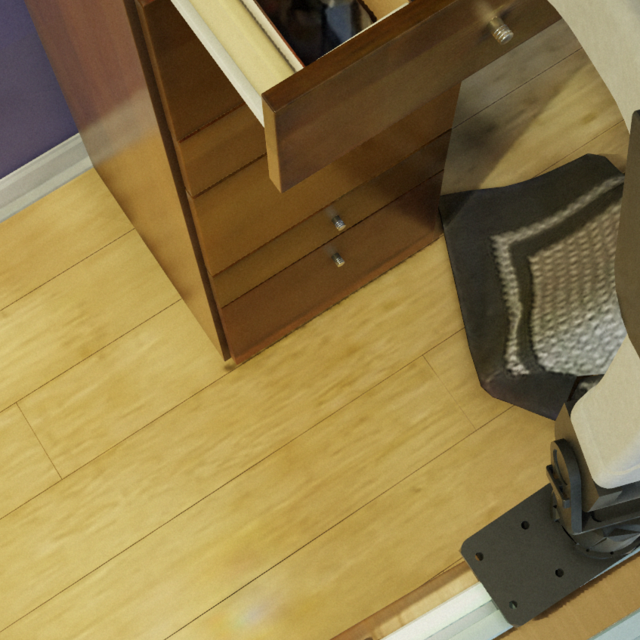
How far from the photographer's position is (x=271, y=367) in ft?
6.080

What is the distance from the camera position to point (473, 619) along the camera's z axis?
88.5cm

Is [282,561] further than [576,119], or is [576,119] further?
[576,119]

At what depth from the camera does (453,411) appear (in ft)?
6.001

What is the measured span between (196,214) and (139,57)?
0.306 metres

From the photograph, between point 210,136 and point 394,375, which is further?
point 394,375

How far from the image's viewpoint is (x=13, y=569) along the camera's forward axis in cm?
176.6

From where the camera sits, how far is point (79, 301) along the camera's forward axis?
74.38 inches

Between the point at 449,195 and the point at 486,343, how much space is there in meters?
0.247

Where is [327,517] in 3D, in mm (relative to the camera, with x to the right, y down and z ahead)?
(11, 282, 1783)

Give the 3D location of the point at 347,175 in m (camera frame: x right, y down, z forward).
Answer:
(0.033, -0.169, 1.473)

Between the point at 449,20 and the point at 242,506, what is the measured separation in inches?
43.36

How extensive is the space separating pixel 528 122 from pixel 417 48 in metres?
1.194

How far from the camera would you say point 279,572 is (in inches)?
69.32

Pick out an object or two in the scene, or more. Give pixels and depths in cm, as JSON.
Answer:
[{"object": "drawer", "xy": [358, 249], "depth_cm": 172.2}]

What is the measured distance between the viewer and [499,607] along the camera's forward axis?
87.4 cm

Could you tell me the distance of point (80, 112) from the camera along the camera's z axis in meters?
1.667

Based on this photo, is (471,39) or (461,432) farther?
(461,432)
